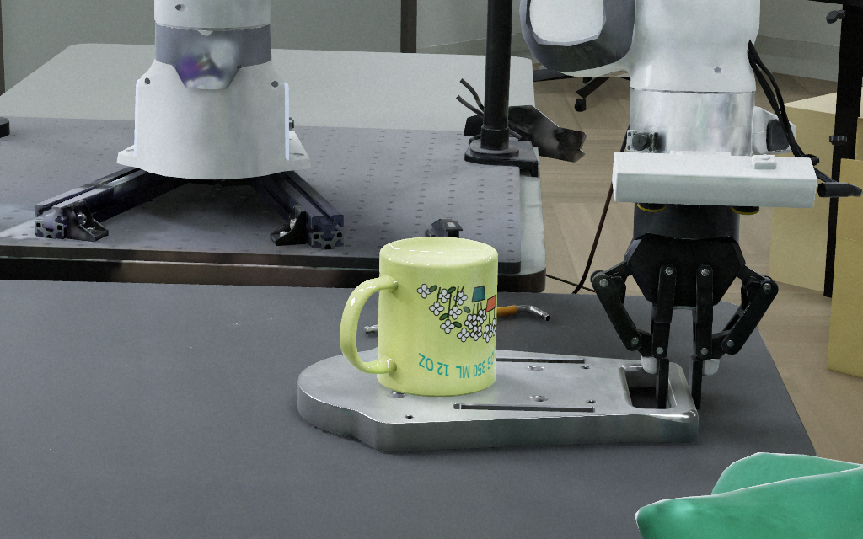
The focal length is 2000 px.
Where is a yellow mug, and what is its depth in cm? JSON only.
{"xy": [424, 314], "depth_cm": 138.7}
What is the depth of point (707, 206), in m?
1.384
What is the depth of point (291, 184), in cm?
196.4
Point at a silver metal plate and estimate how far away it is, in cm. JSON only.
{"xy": [517, 394], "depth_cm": 141.1}
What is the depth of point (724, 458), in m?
1.353
